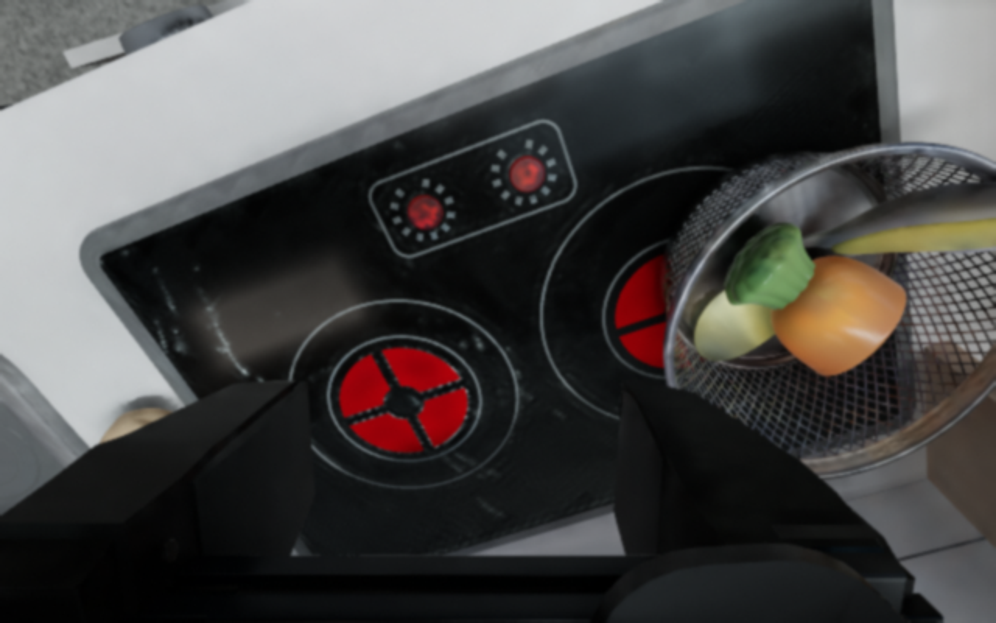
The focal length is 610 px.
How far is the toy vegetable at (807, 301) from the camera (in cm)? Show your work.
Physical size ~ 3.2 cm
Endpoints: (781, 342), (838, 256)
Apparent size = sqrt((838 - 781)**2 + (342 - 256)**2) = 103 px
Distance from the camera = focal length * physical size / apparent size = 610 * 3.2 / 103 = 19.0 cm
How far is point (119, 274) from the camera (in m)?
0.213
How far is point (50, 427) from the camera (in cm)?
24.0
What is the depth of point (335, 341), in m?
0.229
